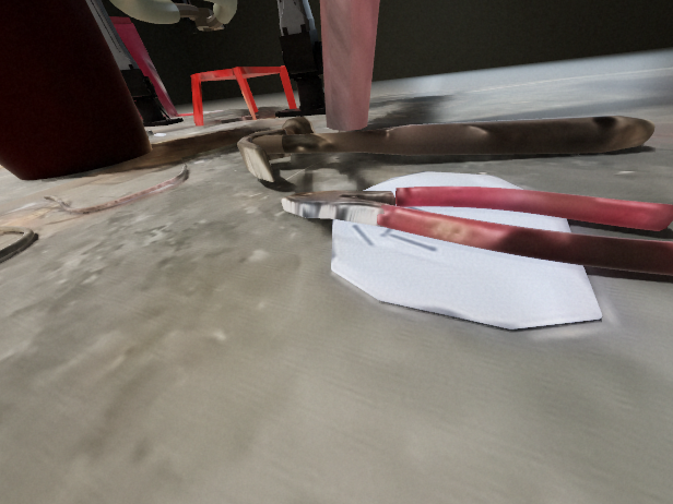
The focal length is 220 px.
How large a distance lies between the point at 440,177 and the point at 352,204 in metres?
0.080

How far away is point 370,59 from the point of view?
0.230 m

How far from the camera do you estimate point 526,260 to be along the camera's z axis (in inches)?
3.33

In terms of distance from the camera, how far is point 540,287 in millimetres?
74

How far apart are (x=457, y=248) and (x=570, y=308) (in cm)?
3.9

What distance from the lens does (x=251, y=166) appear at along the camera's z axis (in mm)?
171

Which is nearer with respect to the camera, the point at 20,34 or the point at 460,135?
the point at 460,135

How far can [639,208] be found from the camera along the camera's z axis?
0.286ft

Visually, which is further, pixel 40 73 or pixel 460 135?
pixel 40 73

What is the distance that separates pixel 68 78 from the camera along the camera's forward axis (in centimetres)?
25.3

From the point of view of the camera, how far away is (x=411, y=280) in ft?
0.271

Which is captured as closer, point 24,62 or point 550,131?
point 550,131

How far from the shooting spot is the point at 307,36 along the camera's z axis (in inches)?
17.04

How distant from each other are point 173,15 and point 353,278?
7.31 inches

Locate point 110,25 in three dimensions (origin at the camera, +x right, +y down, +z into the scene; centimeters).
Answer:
(-61.9, -62.4, 59.9)

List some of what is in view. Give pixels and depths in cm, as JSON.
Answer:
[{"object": "white paper disc", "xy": [498, 283], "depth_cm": 7.7}, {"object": "thin curved strand", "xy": [84, 208], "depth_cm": 17.5}, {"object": "pink chair", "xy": [349, 25], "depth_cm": 20.1}, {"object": "beige handled shears", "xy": [155, 11], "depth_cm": 10.8}, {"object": "red handled pliers", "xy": [546, 249], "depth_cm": 7.7}]

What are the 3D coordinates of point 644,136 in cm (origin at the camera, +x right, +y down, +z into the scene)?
(21.9, -8.3, 15.3)

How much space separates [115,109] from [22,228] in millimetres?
246
